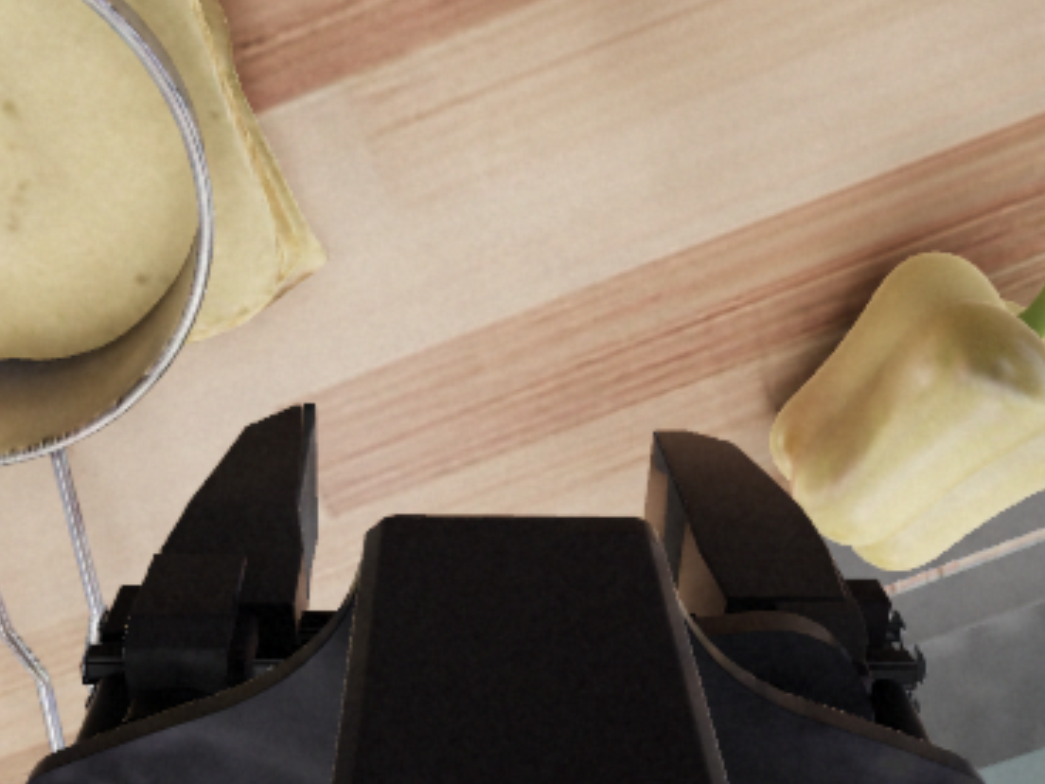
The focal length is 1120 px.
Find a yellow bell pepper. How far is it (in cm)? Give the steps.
Position in the image: (927, 450)
Edge pixels: (877, 291), (1006, 508)
Span in pixels = √((1006 − 877)² + (508 − 291)²) = 252 px
Actual span ≈ 4.8 cm
Depth = focal length × actual span / span in pixels = 1120 × 4.8 / 252 = 21.3 cm
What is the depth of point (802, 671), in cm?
12.3
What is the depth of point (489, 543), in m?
0.10
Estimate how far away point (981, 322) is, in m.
0.21
